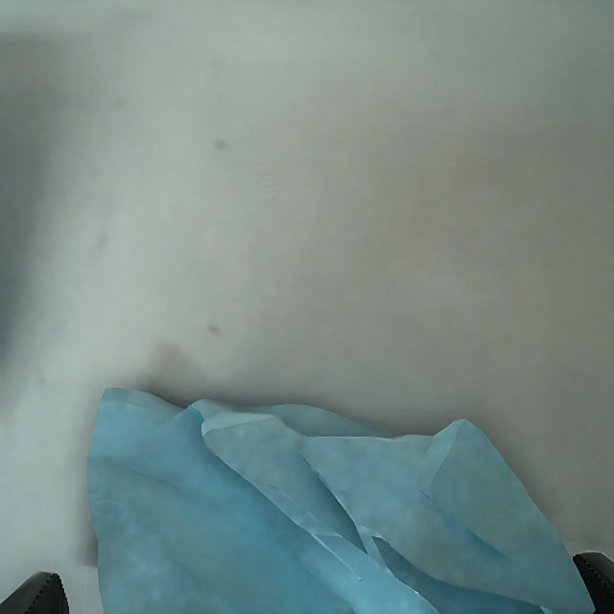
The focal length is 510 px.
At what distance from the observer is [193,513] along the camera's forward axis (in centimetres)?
9.3

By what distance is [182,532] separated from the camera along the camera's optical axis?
0.090 metres

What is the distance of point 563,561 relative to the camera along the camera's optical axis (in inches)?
3.08

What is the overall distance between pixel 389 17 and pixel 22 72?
0.224 ft

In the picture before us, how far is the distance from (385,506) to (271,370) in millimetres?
37

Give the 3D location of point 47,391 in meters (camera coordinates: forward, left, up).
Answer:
(0.100, 0.051, -0.017)

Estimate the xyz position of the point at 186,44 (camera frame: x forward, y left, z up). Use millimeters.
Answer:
(94, 22, 48)

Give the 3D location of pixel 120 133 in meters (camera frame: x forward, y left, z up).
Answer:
(0.096, 0.035, 0.032)

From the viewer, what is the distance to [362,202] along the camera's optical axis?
3.83 inches

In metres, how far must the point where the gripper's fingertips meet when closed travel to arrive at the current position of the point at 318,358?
0.042

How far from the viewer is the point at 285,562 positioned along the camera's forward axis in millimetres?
99

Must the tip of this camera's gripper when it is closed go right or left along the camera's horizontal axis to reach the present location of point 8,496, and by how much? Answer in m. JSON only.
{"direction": "left", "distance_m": 0.061}

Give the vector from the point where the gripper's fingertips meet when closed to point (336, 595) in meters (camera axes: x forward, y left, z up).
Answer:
(0.009, -0.005, -0.006)

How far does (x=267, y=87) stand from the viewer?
3.74 inches

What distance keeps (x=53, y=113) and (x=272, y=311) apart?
0.055 m

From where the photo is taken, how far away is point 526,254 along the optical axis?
9.9cm

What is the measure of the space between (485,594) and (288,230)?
0.071 meters

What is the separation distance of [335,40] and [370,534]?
0.085 meters

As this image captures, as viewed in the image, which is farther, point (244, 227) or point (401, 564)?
point (244, 227)

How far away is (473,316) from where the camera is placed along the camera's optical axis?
0.100 metres

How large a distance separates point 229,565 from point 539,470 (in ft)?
0.207

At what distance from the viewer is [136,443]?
9.1 centimetres

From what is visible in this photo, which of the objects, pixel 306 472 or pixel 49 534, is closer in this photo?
pixel 306 472
